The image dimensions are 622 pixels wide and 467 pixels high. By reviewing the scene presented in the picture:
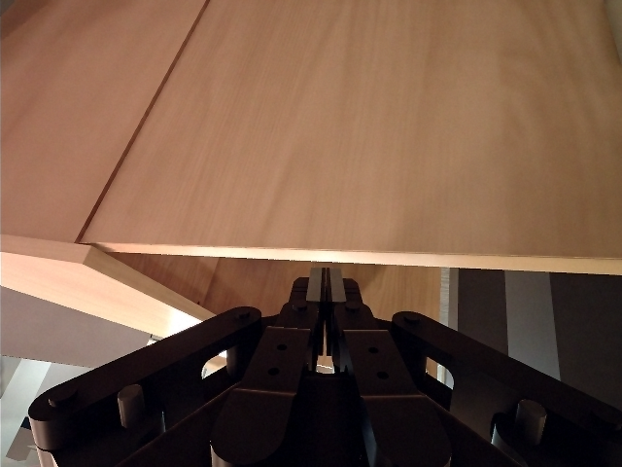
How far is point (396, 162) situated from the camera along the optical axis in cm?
22.3

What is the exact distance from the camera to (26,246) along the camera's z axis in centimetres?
31.4

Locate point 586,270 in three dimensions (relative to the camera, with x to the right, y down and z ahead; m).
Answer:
(0.137, 0.019, 0.167)

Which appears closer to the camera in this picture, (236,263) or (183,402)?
(183,402)

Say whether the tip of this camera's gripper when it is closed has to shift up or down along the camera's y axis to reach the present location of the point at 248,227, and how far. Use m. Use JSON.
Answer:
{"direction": "up", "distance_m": 0.031}

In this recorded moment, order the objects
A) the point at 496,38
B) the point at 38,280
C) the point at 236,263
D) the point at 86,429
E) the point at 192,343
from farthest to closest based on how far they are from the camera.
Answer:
the point at 236,263, the point at 38,280, the point at 496,38, the point at 192,343, the point at 86,429

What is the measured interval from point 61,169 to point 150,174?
117mm

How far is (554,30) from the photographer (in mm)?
226

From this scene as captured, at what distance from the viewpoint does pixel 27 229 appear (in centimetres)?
32.7

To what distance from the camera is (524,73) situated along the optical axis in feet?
0.718

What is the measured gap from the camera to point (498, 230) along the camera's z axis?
0.585 ft

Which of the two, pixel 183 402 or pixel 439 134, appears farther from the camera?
pixel 439 134

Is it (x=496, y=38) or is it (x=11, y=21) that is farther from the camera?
(x=11, y=21)

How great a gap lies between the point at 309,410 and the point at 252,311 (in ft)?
0.145

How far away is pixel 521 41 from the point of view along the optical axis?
232 millimetres

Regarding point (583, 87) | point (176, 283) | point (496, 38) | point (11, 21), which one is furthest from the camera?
point (176, 283)

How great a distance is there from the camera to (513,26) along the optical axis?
0.241m

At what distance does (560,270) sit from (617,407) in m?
0.227

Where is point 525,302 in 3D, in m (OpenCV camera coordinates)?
(0.261, 0.083, 0.410)

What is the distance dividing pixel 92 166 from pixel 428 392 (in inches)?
14.95

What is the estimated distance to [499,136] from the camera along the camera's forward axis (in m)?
0.204

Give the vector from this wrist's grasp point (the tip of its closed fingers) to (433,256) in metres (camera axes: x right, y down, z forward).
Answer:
(0.062, -0.014, 0.037)

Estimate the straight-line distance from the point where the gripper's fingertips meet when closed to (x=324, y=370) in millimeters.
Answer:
1468

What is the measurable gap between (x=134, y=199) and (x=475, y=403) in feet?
1.031

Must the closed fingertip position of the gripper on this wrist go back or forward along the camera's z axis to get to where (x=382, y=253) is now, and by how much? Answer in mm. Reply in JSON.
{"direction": "forward", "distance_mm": 47}

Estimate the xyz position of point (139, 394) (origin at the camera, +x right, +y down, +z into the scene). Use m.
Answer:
(-0.037, 0.035, 0.073)

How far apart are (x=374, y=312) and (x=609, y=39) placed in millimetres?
998
